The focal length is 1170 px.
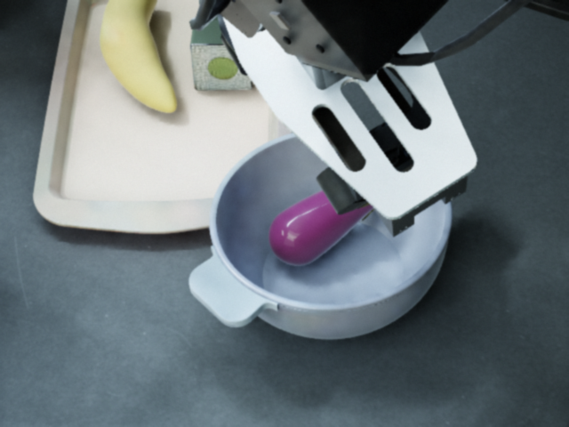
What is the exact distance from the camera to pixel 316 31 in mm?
268

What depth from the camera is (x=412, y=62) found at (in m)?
0.291

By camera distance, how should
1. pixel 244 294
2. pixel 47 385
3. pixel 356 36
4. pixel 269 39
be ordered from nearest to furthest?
pixel 356 36, pixel 269 39, pixel 244 294, pixel 47 385

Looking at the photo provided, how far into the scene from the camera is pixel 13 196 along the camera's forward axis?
2.216ft

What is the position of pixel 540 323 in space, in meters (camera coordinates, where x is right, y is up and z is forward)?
(0.131, -0.056, 0.600)

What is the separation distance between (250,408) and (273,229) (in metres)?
0.096

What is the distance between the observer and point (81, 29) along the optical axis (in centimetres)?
75.5

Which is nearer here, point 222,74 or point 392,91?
point 392,91

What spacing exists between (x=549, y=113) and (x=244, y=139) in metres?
0.182

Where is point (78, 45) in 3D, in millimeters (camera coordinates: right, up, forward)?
(-131, 107, 745)

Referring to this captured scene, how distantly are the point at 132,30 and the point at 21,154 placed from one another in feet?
0.327

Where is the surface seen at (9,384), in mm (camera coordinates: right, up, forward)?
(-139, -87, 594)

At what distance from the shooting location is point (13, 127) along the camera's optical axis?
0.711m

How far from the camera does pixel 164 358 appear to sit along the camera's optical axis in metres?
0.599

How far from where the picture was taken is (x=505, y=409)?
56.9 centimetres

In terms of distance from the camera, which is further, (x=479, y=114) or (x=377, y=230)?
(x=479, y=114)

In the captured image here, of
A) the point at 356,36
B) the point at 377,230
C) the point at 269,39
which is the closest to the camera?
the point at 356,36

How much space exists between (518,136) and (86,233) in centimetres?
25.5

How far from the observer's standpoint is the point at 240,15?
0.390m

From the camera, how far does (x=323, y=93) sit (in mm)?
455

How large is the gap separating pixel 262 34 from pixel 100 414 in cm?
22.1

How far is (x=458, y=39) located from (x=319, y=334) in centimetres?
31.1

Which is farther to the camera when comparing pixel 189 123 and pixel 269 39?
pixel 189 123
